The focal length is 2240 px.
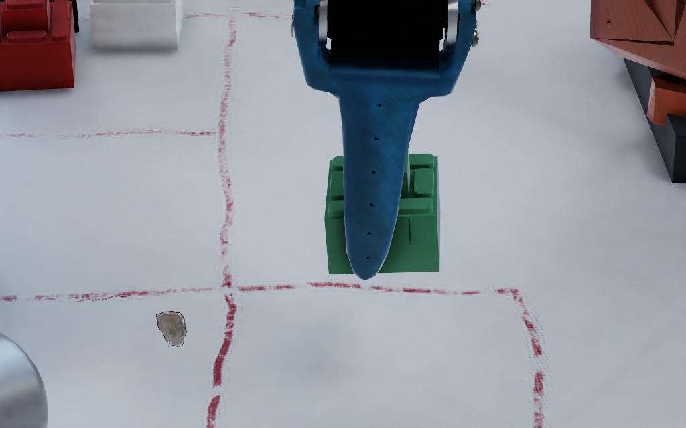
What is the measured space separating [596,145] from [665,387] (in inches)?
5.47

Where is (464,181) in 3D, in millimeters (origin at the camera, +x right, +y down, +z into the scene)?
(42, -11, 767)

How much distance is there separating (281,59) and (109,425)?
0.732 feet

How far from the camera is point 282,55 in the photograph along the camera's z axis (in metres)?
0.842

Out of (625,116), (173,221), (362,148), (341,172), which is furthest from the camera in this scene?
(625,116)

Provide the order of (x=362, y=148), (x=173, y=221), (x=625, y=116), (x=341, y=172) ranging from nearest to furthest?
(x=362, y=148), (x=341, y=172), (x=173, y=221), (x=625, y=116)

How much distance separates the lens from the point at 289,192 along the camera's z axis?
76.2 cm

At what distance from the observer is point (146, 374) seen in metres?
0.677

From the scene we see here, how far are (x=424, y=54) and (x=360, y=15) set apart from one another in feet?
0.068

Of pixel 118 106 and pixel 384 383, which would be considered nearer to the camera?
pixel 384 383

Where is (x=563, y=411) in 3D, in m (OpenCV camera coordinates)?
(0.065, 0.058, 0.660)

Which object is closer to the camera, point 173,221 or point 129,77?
point 173,221

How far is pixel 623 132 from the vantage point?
0.793m

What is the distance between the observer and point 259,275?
2.364 feet

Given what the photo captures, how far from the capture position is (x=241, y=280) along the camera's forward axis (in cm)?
71.8

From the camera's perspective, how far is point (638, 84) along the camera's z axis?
2.663 ft

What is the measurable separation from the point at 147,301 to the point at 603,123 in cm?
18.8

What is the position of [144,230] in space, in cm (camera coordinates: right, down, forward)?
(-6.6, 0.5, 74.3)

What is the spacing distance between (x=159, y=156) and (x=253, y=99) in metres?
0.050

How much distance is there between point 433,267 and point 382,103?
0.205ft

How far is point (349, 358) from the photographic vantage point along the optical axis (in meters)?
0.683

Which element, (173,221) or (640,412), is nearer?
(640,412)

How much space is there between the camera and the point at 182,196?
76.0 cm
